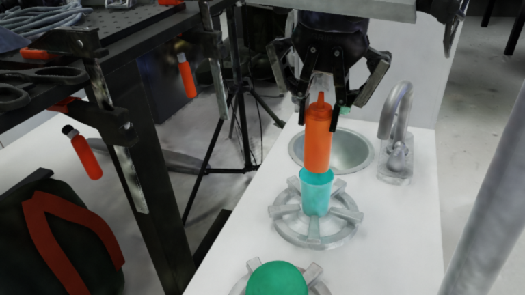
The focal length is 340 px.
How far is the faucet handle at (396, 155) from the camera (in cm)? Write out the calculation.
Real size ≈ 5.5 cm
Endpoints: (393, 171), (400, 140)
Size in the image = sqrt((400 - 393)^2 + (171 - 140)^2) = 32 px
Distance = focal length * real size / size in the image = 340 * 5.5 / 32 = 58.4 cm
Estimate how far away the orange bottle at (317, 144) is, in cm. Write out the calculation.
Real size ≈ 3.4 cm
Endpoints: (304, 144), (331, 145)
Size in the image = sqrt((331 - 304)^2 + (145 - 144)^2) = 27 px
Distance = focal length * real size / size in the image = 340 * 3.4 / 27 = 42.8 cm
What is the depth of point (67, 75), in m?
0.367
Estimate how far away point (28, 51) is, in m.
0.372
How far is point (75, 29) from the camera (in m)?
0.346
